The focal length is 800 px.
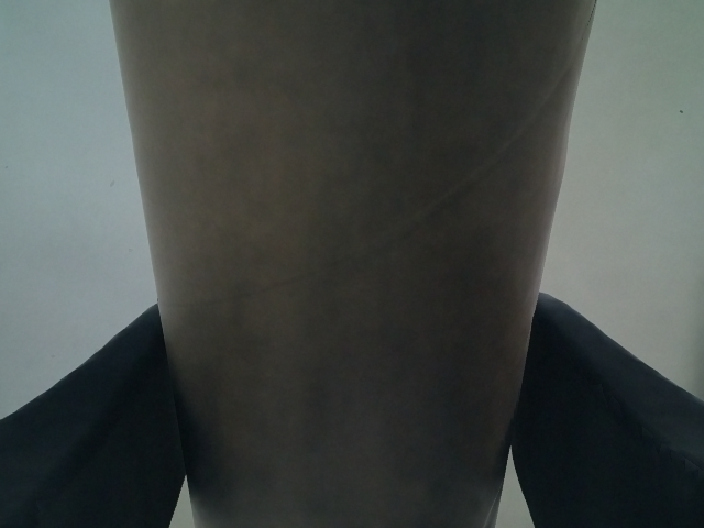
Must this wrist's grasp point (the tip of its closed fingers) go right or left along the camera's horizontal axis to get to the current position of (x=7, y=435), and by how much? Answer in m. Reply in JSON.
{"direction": "left", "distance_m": 0.034}

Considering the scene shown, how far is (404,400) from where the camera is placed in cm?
8.6

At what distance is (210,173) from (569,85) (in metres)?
0.035

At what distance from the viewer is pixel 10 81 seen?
351mm

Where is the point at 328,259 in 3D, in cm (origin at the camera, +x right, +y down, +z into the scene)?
(-0.2, 0.0, 7.4)

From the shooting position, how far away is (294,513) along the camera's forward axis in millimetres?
97

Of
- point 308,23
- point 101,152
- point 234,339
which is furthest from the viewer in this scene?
point 101,152

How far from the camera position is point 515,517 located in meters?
0.409

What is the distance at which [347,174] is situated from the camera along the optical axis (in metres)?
0.069

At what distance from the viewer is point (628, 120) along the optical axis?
0.430m

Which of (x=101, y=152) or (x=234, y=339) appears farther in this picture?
(x=101, y=152)

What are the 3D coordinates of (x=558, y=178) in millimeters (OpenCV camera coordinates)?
(22, -9, 85)

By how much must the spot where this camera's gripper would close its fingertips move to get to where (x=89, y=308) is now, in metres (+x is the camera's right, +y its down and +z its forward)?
(-0.144, 0.010, 0.315)

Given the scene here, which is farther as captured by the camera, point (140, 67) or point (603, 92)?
point (603, 92)

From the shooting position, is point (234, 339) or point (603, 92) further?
point (603, 92)

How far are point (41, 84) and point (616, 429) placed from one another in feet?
1.108

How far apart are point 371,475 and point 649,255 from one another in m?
0.349

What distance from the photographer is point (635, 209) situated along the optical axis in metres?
0.416

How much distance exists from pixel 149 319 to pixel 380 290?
0.158ft

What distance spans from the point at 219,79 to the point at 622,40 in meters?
0.424

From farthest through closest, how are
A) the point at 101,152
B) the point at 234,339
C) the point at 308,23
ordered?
the point at 101,152 > the point at 234,339 > the point at 308,23

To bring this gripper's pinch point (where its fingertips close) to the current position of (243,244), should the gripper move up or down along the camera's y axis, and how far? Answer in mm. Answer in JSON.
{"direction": "up", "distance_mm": 17}

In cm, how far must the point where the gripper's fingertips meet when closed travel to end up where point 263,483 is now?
3.5

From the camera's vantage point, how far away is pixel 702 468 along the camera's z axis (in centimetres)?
6.9

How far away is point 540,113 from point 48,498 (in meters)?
0.055

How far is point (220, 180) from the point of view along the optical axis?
73mm

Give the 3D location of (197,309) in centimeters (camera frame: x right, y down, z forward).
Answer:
(-1.6, 0.5, 8.5)
